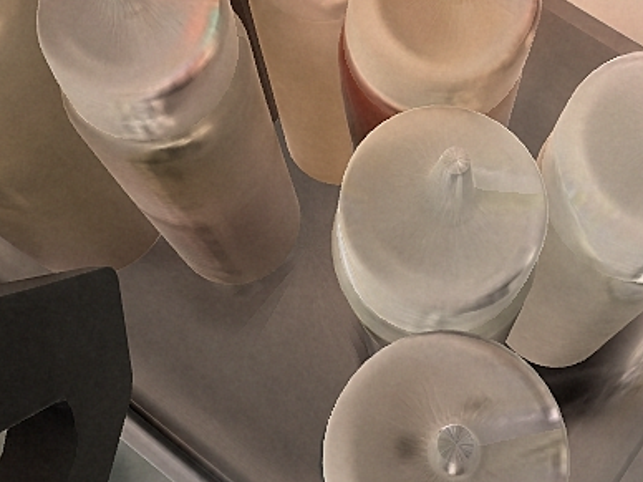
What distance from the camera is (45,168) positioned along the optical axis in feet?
0.864

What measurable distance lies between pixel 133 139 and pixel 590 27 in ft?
0.419

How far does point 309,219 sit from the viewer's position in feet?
1.163

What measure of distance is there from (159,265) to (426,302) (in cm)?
19.0

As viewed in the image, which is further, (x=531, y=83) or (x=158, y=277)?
(x=158, y=277)

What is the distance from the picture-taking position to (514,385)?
17.2cm

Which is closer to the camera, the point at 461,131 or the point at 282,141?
the point at 461,131

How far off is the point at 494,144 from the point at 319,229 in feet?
0.546

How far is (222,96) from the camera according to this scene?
222mm

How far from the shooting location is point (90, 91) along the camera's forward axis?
0.204 m

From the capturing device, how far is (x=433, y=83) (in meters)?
0.199

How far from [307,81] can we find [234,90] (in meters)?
0.057

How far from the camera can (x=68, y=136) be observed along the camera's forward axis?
26.1cm

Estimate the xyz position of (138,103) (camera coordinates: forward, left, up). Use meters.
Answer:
(0.203, 0.041, 0.031)

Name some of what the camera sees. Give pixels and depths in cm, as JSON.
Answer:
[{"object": "short cream squeeze bottle", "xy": [416, 183], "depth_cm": 18.5}, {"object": "beige squeeze bottle", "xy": [153, 14], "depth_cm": 20.1}]

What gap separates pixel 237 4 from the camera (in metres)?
0.281

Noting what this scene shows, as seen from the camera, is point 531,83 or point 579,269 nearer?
point 579,269

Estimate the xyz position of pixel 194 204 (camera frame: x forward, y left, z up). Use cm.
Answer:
(25.8, 3.6, 1.1)
